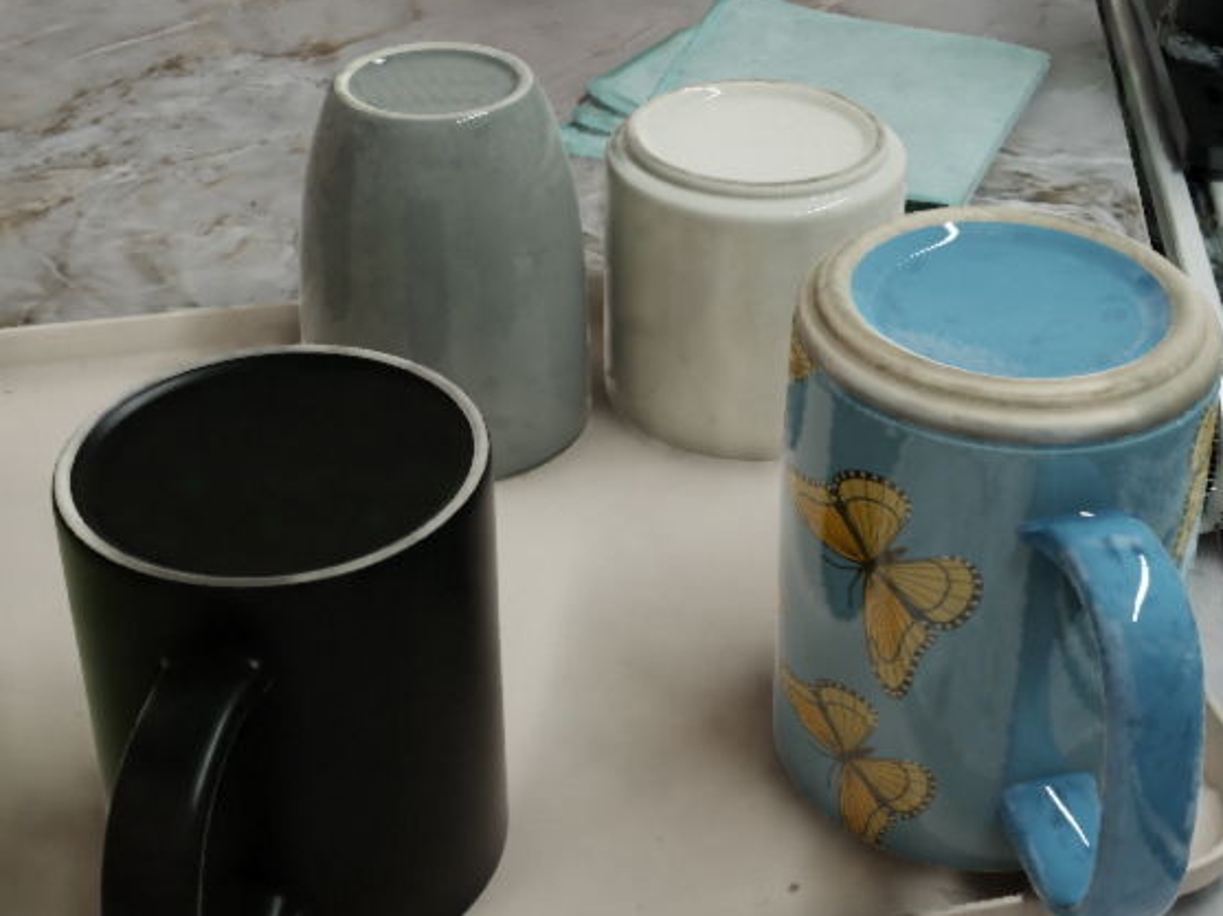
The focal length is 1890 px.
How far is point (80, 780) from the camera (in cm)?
40.9
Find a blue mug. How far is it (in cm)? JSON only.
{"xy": [932, 609], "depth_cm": 36.0}
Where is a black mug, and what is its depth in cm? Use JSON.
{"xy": [365, 620], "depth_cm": 32.6}
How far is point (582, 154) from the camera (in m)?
0.697
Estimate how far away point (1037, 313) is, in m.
0.376
